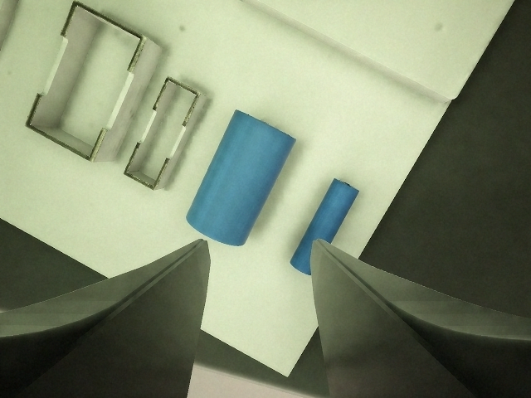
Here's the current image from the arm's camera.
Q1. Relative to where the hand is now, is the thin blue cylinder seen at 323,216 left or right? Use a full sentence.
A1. From the hand's current position, the thin blue cylinder seen at 323,216 is to the right.

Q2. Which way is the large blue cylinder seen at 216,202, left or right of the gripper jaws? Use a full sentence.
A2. Compared with the jaws, the large blue cylinder seen at 216,202 is off to the left.

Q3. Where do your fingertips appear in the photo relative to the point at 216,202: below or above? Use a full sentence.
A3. The fingertips appear below the point at 216,202 in the photo.

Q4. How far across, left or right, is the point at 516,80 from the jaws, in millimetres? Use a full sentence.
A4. The lateral shift required before the jaws line up with the point at 516,80 is 126 millimetres right.

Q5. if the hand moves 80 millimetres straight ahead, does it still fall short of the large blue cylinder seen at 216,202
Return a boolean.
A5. False

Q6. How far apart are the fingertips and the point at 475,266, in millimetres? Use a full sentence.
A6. The distance separating the point at 475,266 from the fingertips is 140 millimetres.

